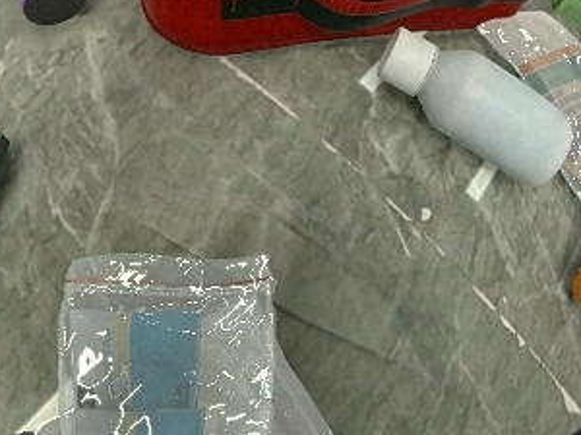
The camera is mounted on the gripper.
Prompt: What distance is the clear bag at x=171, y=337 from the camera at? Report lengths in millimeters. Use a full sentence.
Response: From the viewpoint of this photo, the clear bag at x=171, y=337 is 152 millimeters away.

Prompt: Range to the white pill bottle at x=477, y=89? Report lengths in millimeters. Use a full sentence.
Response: The camera sees the white pill bottle at x=477, y=89 at a depth of 192 millimeters.

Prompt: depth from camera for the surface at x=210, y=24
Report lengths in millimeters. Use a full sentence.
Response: The camera is separated from the surface at x=210, y=24 by 193 millimeters.

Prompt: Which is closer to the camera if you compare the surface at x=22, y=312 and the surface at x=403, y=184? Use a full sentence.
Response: In this photo, of the surface at x=22, y=312 and the surface at x=403, y=184, the one closer to the camera is the surface at x=22, y=312.

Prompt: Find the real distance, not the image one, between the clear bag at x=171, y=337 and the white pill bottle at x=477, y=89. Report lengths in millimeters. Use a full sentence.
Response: The white pill bottle at x=477, y=89 lies at a distance from the clear bag at x=171, y=337 of about 167 millimeters.

